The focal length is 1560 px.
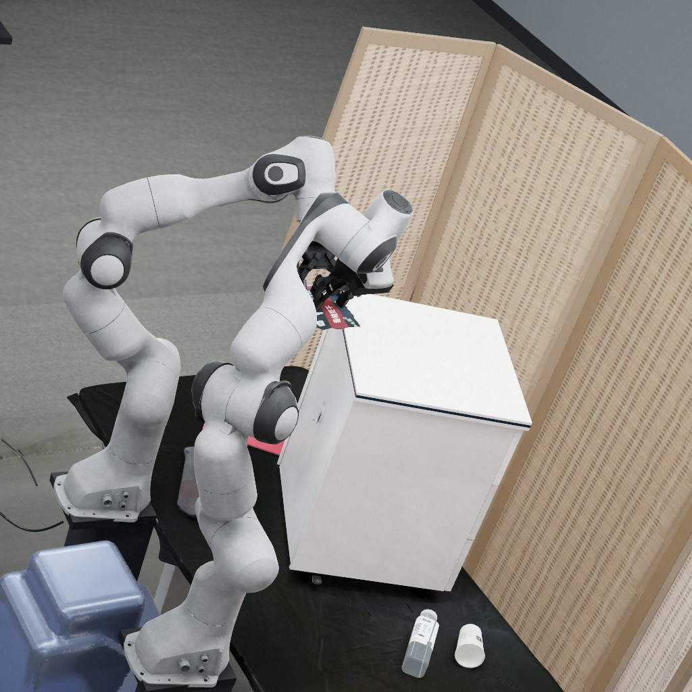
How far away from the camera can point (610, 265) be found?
3.987m

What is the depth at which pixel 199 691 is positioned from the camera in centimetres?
324.5

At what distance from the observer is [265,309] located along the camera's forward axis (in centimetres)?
289.2

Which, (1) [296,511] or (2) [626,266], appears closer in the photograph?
(1) [296,511]

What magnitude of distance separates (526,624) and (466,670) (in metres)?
0.866

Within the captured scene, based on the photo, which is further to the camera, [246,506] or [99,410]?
[99,410]

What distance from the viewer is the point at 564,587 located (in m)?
4.184

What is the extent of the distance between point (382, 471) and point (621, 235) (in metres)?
0.996

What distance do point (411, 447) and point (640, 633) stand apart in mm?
957

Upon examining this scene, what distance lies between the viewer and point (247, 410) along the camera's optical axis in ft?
9.386

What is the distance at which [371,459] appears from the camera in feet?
11.067

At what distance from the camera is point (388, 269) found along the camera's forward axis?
314.8cm

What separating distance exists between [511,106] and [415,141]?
26.6 centimetres

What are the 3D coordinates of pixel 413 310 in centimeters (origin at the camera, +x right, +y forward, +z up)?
(15.5, 359.1, 8.2)

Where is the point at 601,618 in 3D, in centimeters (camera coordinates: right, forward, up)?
(66.5, 405.3, -70.9)

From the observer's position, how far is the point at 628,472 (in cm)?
395.0

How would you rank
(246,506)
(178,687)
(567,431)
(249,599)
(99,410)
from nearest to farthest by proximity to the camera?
1. (246,506)
2. (178,687)
3. (249,599)
4. (99,410)
5. (567,431)
